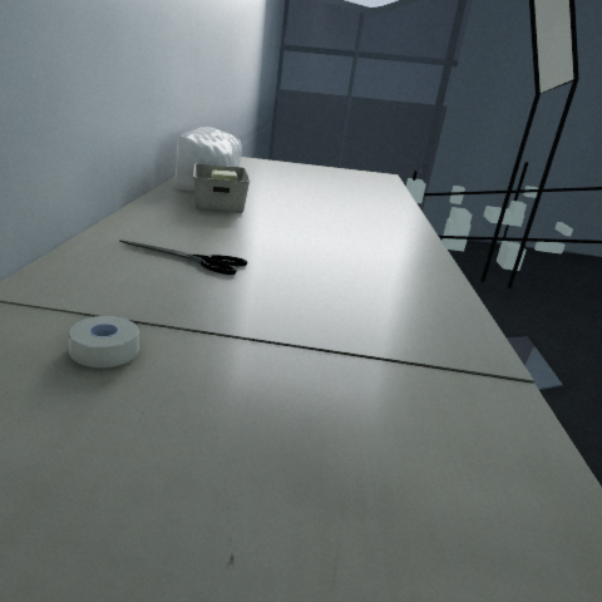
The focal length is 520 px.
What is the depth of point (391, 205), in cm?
139.3
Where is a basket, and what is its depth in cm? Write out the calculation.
Location: (225, 191)
Opposite edges: (194, 186), (248, 190)
Size in pixels = sqrt((248 - 194)**2 + (190 - 186)**2) = 54 px
Real size ~ 11.7 cm
Depth = focal length * real size / size in pixels = 520 * 11.7 / 54 = 112.7 cm
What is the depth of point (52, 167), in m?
0.803
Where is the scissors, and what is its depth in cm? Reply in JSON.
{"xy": [207, 264], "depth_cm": 82.0}
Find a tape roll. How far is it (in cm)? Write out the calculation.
Location: (98, 334)
Opposite edges: (69, 341), (139, 341)
Size in pixels = 139 - 69 = 70 px
Real size ~ 7.2 cm
Depth = focal length * real size / size in pixels = 520 * 7.2 / 70 = 53.5 cm
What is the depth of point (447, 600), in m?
0.330
